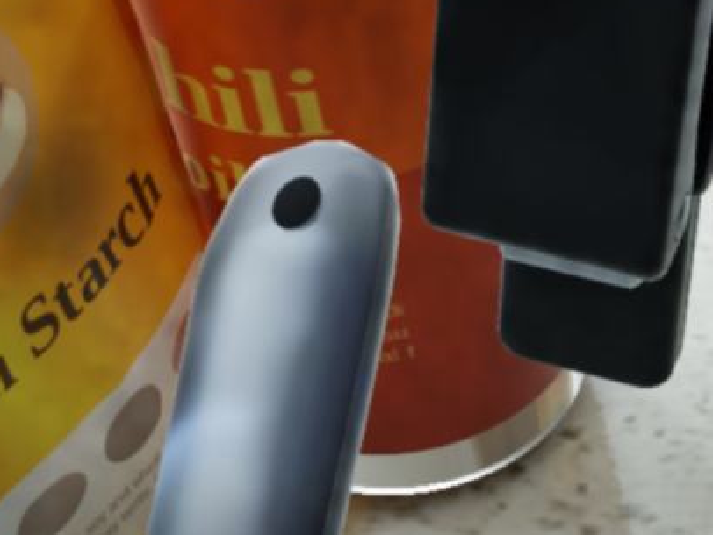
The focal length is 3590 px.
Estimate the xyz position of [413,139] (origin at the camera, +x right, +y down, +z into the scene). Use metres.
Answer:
(0.010, -0.022, 0.629)

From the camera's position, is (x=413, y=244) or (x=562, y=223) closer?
(x=562, y=223)

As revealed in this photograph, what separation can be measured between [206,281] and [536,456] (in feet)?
0.641

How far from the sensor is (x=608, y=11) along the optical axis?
36.0cm

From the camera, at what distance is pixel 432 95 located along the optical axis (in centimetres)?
37.4

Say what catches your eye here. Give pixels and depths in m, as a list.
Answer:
- frying pan (283, 260): 0.511 m

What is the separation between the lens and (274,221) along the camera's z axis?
51.7cm

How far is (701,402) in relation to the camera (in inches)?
27.56

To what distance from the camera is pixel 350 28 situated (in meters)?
0.610

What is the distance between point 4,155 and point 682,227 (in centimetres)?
23.5

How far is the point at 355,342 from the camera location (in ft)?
1.649

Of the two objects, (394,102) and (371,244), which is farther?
(394,102)

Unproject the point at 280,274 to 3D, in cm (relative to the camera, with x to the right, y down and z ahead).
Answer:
(-1.1, 0.1, 50.9)

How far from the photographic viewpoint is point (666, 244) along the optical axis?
378 millimetres

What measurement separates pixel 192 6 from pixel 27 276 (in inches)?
2.13

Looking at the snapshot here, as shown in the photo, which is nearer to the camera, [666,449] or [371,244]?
[371,244]

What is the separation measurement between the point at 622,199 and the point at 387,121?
0.252 meters

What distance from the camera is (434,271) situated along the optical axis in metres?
0.650
